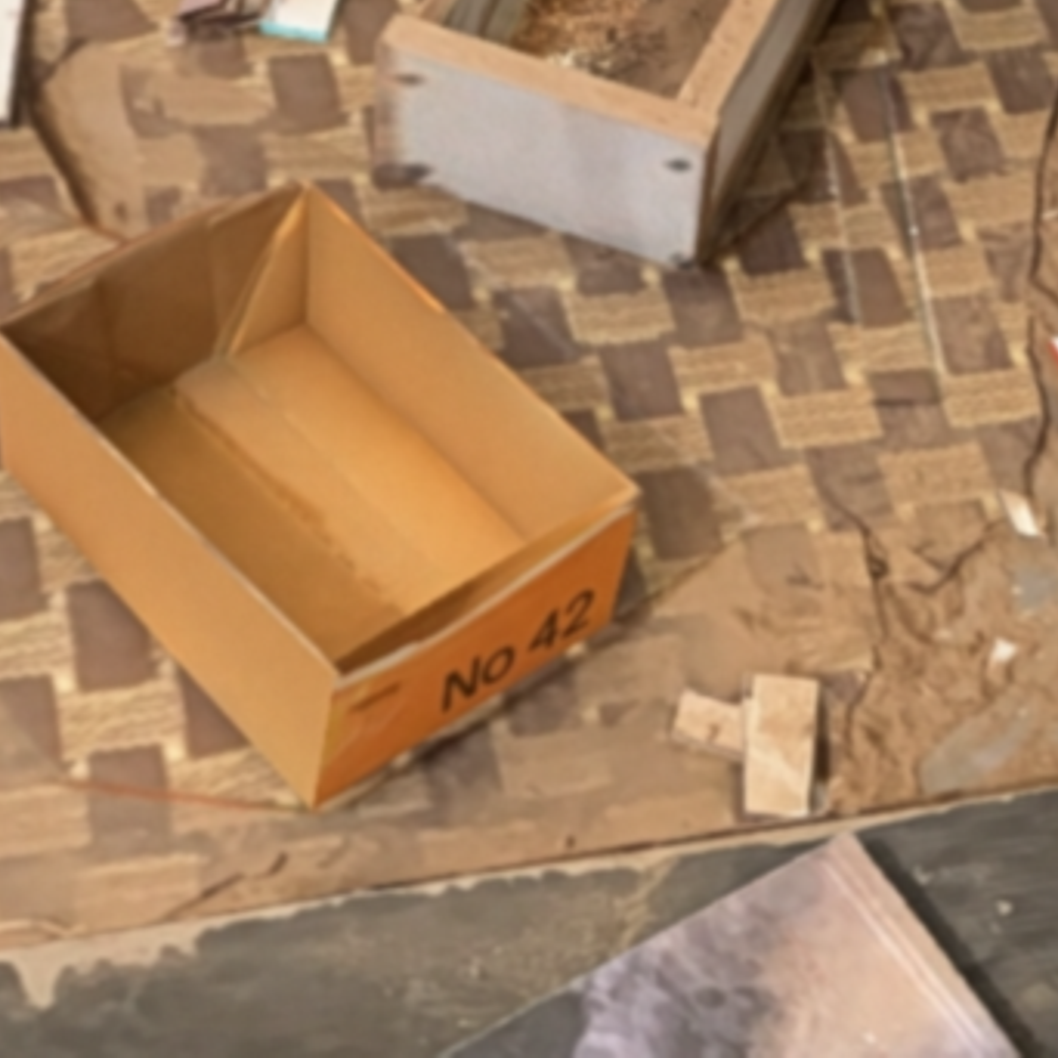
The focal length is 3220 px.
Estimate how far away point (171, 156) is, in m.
1.413
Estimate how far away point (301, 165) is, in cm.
142.0
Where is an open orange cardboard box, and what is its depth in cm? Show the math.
Pixel: (456, 542)
Edge pixels: (114, 247), (509, 686)
Size in pixels = √((509 − 114)² + (686 − 247)²) = 591 px
Real size ≈ 23.3 cm
Depth = focal length × real size ÷ size in pixels = 3220 × 23.3 ÷ 591 = 126.9 cm
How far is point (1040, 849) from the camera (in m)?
1.223
